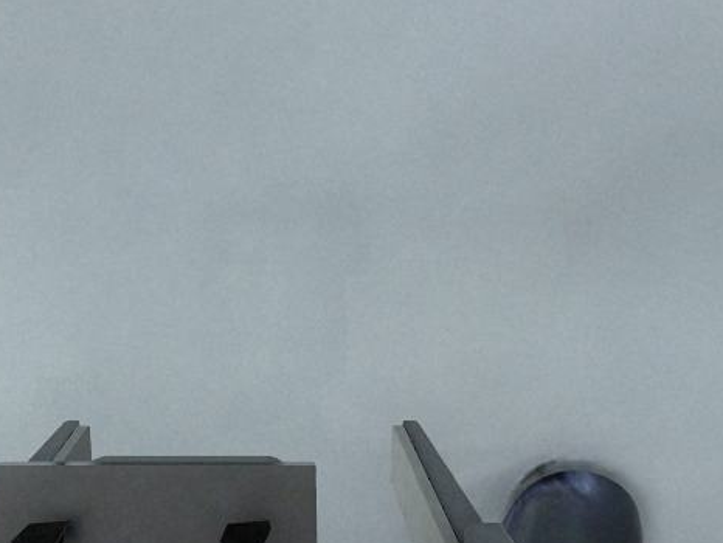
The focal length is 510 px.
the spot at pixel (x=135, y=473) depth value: 4.1 cm
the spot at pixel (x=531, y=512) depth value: 26.5 cm
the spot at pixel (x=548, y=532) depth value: 25.9 cm
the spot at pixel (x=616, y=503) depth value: 27.0 cm
